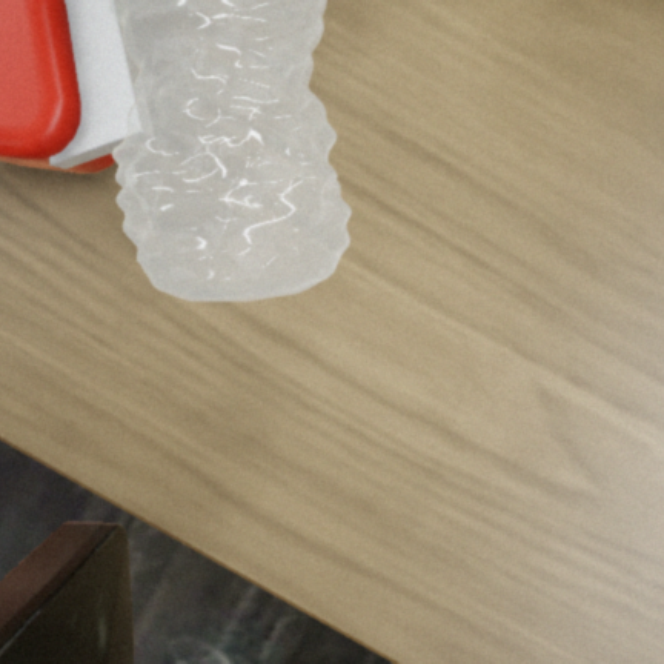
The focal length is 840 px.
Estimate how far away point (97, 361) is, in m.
0.285
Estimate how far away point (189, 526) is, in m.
0.288
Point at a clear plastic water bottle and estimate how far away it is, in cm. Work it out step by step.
Pixel: (234, 232)
Opposite edges: (112, 152), (331, 147)
Apparent size = sqrt((331 - 112)^2 + (152 - 147)^2) = 219 px
True size: about 5.9 cm
Depth = focal length * true size / apparent size = 840 * 5.9 / 219 = 22.6 cm
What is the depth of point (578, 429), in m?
0.279
